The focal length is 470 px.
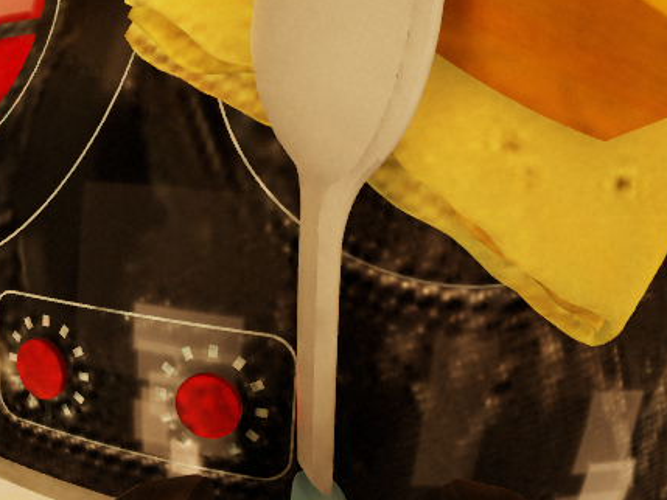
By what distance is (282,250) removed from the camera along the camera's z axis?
77 mm

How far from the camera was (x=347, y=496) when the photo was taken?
7.8cm

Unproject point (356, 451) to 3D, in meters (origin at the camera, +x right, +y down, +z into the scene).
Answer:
(0.004, 0.035, 0.077)

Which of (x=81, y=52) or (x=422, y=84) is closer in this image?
(x=422, y=84)

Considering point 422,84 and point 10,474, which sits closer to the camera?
point 422,84

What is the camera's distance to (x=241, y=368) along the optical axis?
3.07 inches

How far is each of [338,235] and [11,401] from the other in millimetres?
83

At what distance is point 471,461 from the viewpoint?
3.00 inches

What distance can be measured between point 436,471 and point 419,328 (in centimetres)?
2.7

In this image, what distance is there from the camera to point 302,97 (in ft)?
0.142

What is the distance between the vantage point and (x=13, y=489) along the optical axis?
0.087 m

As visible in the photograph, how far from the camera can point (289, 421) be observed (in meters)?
0.078

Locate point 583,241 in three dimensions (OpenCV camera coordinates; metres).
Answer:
(0.039, -0.002, 0.066)

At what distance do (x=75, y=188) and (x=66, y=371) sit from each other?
3.5cm

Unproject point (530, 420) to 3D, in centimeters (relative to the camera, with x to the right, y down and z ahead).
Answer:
(3.5, 3.1, 7.5)

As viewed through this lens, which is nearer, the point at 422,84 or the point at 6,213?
the point at 422,84

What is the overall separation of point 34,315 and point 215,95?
56mm

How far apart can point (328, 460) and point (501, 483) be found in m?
0.039

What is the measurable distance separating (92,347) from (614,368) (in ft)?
0.323

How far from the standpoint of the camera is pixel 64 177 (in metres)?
0.079

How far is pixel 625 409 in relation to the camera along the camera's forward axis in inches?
2.92
